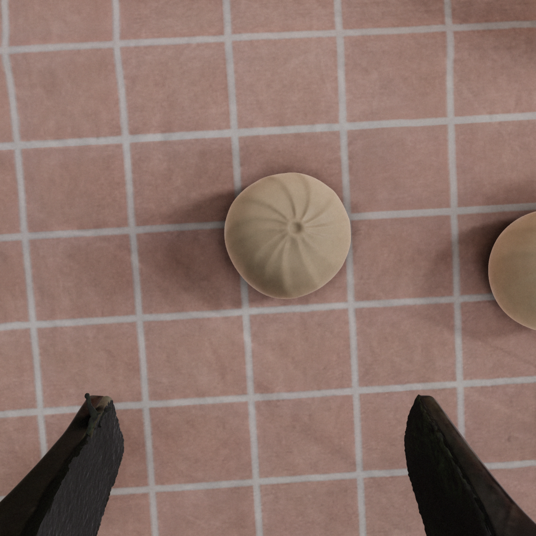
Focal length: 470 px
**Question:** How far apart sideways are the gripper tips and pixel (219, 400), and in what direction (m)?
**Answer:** Around 0.020 m left.

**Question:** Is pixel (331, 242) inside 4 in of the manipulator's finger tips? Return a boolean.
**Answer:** True

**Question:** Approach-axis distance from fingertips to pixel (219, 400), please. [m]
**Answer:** Roughly 0.056 m.

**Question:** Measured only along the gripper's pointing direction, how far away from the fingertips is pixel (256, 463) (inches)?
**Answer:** 1.6 in more.

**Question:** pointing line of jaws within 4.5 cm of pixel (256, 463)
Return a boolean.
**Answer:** False

